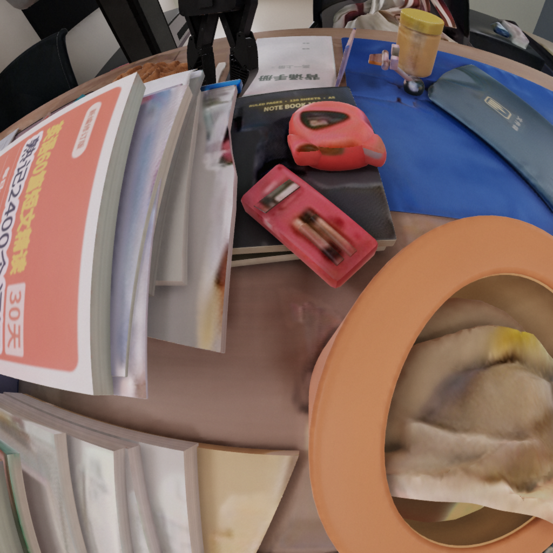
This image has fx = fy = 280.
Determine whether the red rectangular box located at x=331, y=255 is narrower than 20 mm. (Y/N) N
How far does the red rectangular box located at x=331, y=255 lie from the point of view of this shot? Approx. 183 mm
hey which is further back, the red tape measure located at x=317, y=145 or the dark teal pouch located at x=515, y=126 The dark teal pouch
